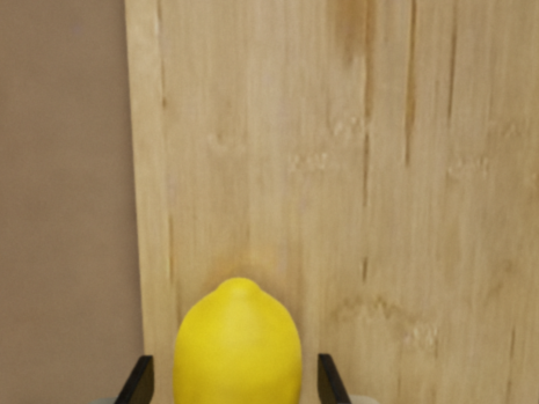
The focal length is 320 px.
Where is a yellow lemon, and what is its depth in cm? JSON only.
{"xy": [213, 401], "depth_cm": 12.7}
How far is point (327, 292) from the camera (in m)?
0.19
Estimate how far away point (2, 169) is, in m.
0.20
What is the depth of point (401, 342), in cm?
19.1
